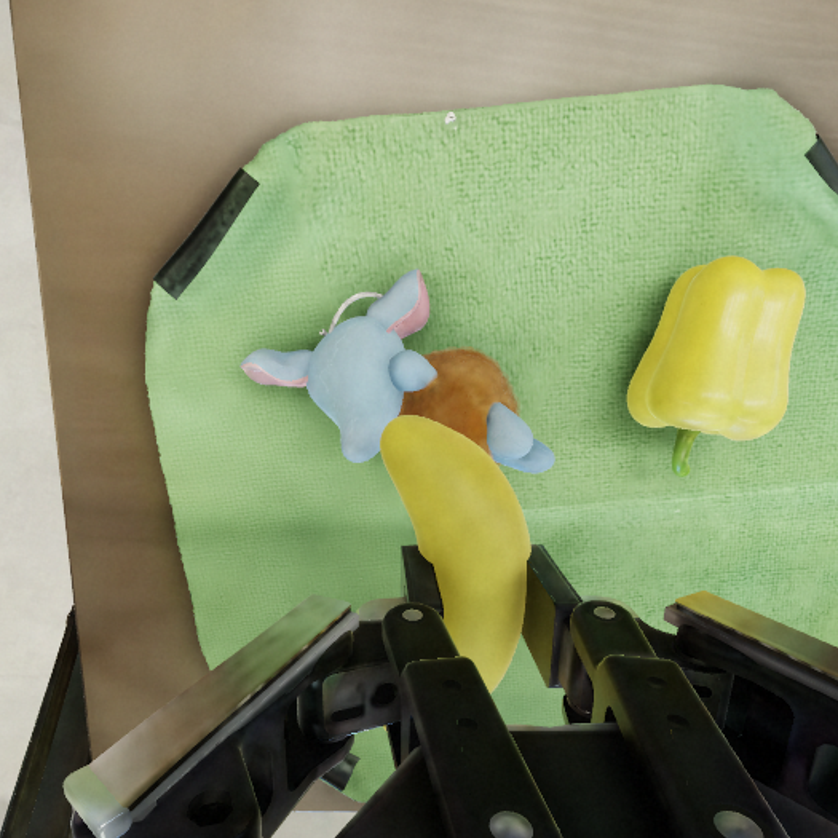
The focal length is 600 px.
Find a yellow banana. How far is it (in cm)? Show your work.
Position in the image: (430, 457)
Edge pixels: (427, 418), (515, 650)
Apparent size = √((515 - 427)² + (650 - 418)²) = 248 px
True size ≈ 6.5 cm
Depth = focal length · true size / apparent size = 600 · 6.5 / 248 = 15.7 cm
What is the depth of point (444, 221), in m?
0.216
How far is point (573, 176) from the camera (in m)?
0.213
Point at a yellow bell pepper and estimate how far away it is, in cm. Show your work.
Position in the image: (688, 369)
Edge pixels: (674, 473), (763, 269)
Apparent size = √((763 - 674)² + (473 - 269)²) = 223 px
True size ≈ 7.2 cm
Depth = focal length · true size / apparent size = 600 · 7.2 / 223 = 19.4 cm
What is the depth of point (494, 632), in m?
0.152
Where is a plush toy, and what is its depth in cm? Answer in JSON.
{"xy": [465, 387], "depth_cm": 19.7}
